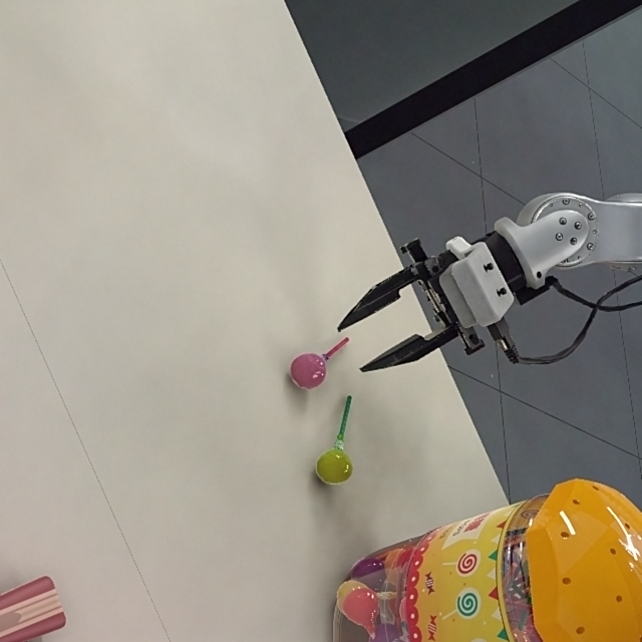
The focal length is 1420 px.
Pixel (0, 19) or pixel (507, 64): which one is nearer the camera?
Pixel (0, 19).
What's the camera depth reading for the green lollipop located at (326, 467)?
The green lollipop located at (326, 467) sits about 1.015 m away.
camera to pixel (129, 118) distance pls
It's roughly 1.011 m from the lens.
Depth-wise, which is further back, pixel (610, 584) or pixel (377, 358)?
Pixel (377, 358) is further.
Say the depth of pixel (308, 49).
Roughly 2.478 m from the viewpoint.
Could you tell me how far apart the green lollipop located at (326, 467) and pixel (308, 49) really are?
Roughly 1.574 m.
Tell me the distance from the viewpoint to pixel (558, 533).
0.870 m or so.
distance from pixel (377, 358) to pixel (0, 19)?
Roughly 0.366 m.
